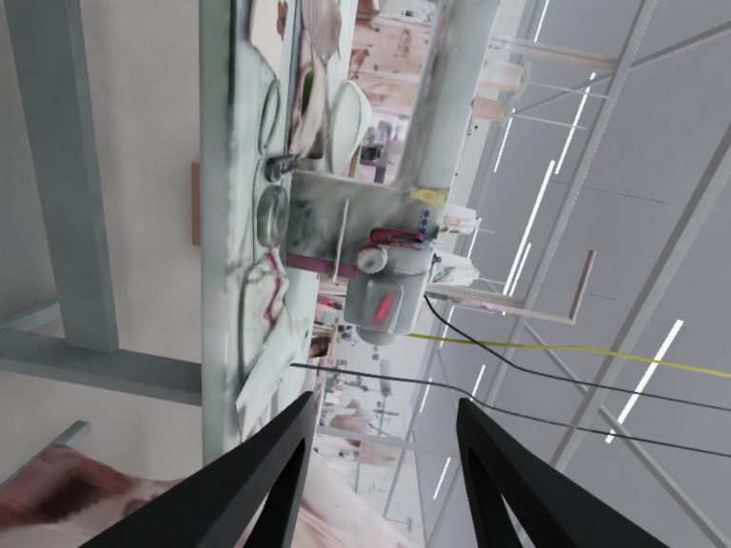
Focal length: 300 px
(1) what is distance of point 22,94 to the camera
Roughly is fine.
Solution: 55 centimeters
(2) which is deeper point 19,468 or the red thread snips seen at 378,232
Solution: Point 19,468
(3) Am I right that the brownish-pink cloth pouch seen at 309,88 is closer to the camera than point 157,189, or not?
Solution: Yes
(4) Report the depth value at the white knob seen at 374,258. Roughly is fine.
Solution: 41 centimeters
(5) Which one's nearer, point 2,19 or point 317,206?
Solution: Point 317,206
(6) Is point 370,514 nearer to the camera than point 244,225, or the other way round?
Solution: Point 244,225
